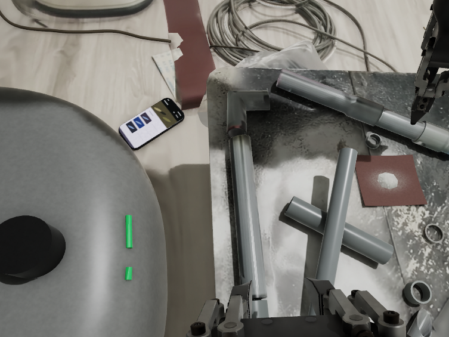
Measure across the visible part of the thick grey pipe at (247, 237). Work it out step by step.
Real span ≈ 20.1 cm
Edge pixels: (237, 135), (254, 299)
Span in the image = √((254 - 237)² + (299 - 135)²) = 165 px
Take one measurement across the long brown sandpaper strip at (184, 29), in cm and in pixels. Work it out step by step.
Real span ≈ 9.4 cm
Edge pixels: (170, 32), (203, 27)
Span in the image = √((203 - 170)² + (32 - 27)²) = 33 px
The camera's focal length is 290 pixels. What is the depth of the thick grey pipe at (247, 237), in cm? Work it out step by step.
Distance = focal length × real span / span in the image = 290 × 20.1 / 165 = 35.3 cm
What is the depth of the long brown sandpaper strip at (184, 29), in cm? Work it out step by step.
Distance = focal length × real span / span in the image = 290 × 9.4 / 33 = 82.6 cm
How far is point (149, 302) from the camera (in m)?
0.373
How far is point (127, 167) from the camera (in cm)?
40.3
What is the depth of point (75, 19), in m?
0.777
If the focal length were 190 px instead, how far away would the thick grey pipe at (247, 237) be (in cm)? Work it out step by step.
Distance = focal length × real span / span in the image = 190 × 20.1 / 165 = 23.1 cm
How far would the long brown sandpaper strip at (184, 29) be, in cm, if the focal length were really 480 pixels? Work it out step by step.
Distance = focal length × real span / span in the image = 480 × 9.4 / 33 = 136.7 cm
